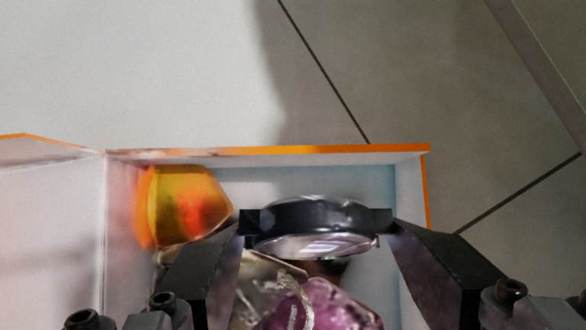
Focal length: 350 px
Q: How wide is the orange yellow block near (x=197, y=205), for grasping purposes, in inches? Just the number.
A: 2.1
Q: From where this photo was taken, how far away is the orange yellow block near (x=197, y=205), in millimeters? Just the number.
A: 226
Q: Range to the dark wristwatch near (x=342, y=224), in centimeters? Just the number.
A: 10.9
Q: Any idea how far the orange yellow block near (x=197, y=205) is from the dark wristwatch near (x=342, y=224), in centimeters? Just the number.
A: 14.1
